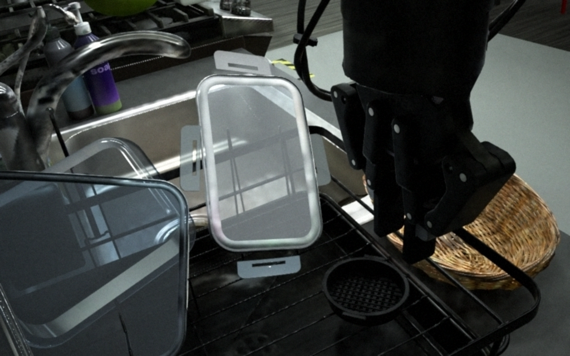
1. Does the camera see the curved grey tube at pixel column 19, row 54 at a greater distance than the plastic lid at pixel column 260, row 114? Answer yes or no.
Yes.
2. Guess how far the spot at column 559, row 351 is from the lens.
Approx. 417 mm.
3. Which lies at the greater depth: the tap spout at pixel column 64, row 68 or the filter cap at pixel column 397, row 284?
The tap spout.
